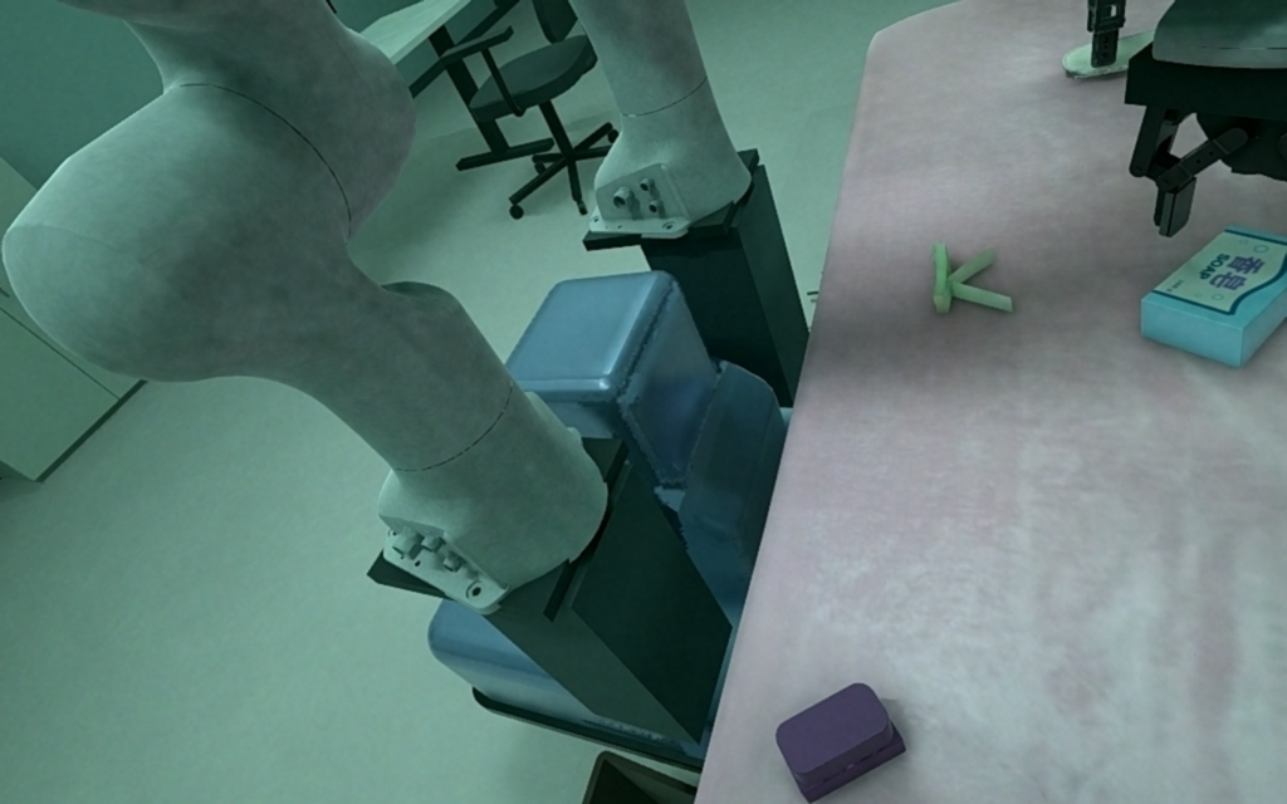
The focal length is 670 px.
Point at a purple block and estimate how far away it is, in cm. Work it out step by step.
Location: (851, 722)
Endpoints: (788, 767), (887, 713)
Size in pixels = sqrt((887 - 788)**2 + (767 - 713)**2) = 113 px
Physical size ~ 5.9 cm
Distance from the camera = focal length * physical size / size in pixels = 670 * 5.9 / 113 = 35.0 cm
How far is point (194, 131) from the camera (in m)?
0.305
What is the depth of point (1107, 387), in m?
0.478
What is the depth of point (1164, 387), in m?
0.462
